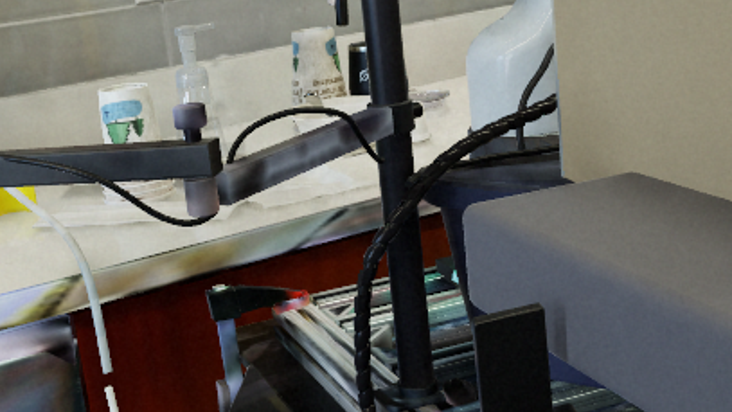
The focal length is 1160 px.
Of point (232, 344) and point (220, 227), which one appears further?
point (220, 227)

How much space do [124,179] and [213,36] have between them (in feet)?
3.87

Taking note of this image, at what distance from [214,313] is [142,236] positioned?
0.17 metres

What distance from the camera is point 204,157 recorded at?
647mm

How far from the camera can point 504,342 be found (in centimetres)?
62.1

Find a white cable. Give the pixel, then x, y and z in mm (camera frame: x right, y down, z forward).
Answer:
(18, 197), at (-365, -10, 1201)

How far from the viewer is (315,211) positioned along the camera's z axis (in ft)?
4.12

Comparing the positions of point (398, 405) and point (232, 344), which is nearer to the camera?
point (398, 405)

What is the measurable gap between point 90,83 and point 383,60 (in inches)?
38.77

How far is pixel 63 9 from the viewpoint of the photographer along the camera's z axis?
167.8 centimetres

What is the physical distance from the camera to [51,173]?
67.3cm

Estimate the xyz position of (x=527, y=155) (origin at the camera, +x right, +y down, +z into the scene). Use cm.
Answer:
(12.8, -4.0, 92.5)

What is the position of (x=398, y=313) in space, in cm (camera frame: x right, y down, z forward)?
(2.4, 8.1, 87.2)

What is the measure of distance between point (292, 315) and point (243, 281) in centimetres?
13.6

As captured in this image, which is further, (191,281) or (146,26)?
(146,26)

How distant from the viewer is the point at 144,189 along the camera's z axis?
1.36 m

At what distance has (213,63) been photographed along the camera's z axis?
5.927ft

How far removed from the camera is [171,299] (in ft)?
3.90
